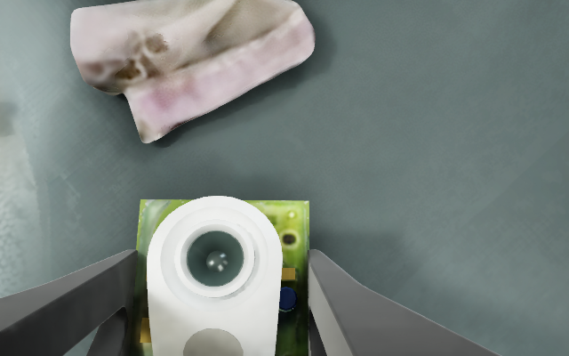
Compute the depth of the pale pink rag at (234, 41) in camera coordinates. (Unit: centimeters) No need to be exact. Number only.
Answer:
16
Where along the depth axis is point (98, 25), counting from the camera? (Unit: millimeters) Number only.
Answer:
150
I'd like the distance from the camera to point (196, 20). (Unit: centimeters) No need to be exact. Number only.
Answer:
16
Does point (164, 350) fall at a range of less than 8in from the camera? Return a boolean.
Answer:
true
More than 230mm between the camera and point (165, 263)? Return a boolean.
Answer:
false
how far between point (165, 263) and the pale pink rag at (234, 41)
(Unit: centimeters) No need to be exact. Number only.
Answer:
8
